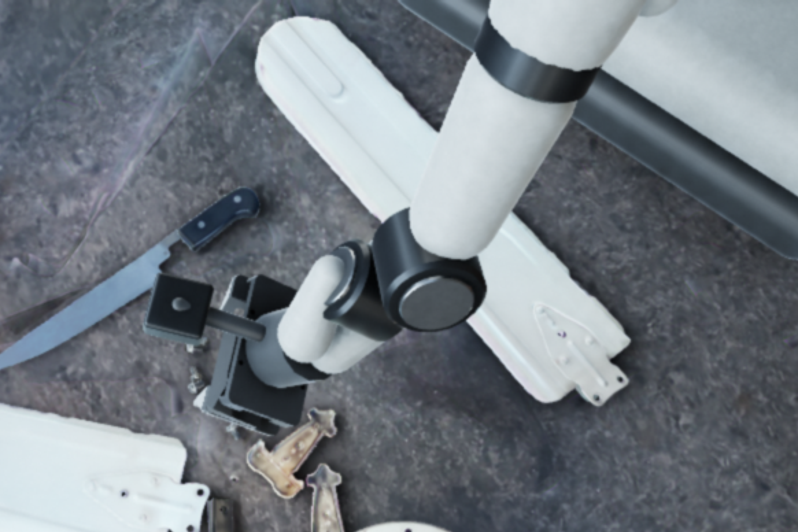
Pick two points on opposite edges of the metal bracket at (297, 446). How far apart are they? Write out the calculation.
Real size ≈ 8.9 cm
Edges: (266, 478), (333, 411)
Size in pixels = sqrt((333 - 266)^2 + (478 - 411)^2) = 95 px
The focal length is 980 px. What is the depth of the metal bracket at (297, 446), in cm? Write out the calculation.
Distance from the camera = focal length * real size / size in pixels = 980 * 8.9 / 95 = 91.8 cm
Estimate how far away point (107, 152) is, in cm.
98.4
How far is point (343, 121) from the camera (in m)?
1.005
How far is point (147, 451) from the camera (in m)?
0.888
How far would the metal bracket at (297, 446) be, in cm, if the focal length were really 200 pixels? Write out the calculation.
Distance from the camera = focal length * real size / size in pixels = 200 * 8.9 / 95 = 18.7 cm
